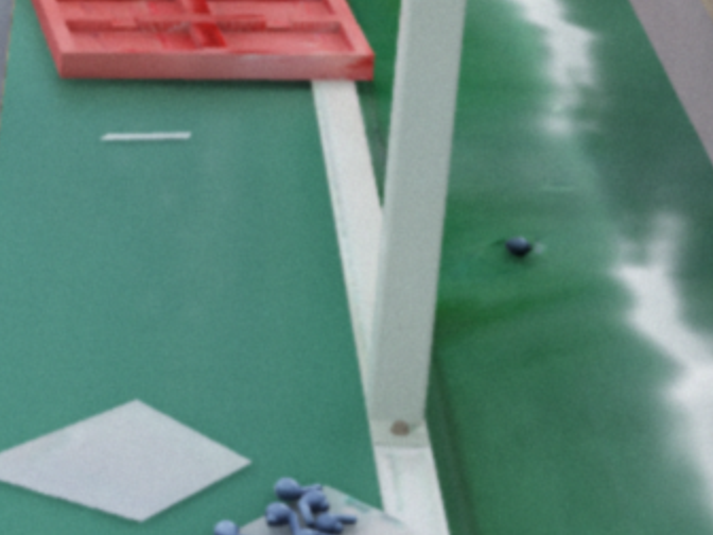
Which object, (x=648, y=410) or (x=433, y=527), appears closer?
(x=433, y=527)

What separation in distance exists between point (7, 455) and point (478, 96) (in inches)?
34.47

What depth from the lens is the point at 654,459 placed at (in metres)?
1.96

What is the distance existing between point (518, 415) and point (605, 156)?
0.55 metres

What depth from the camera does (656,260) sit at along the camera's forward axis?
2.29m

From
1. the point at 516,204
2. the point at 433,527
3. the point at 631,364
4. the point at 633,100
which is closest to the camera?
the point at 433,527

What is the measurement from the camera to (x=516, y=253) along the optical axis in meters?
2.26

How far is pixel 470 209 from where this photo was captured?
2359mm

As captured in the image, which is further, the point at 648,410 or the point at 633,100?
the point at 633,100

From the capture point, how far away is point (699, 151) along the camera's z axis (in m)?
2.53

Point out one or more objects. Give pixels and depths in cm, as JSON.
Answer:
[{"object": "red tray", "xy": [268, 5], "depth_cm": 275.8}, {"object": "white paper", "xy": [155, 453], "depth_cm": 189.2}]

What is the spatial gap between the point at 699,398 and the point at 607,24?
0.87 metres

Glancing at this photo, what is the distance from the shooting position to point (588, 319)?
2.17 meters

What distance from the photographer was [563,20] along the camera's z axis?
9.353ft

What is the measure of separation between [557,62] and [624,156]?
0.25 metres

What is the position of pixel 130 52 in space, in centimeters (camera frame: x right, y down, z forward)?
(-21.0, -20.0, 256.3)

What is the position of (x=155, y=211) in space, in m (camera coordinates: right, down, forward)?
(-0.167, -0.047, 2.290)

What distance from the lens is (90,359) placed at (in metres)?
2.02
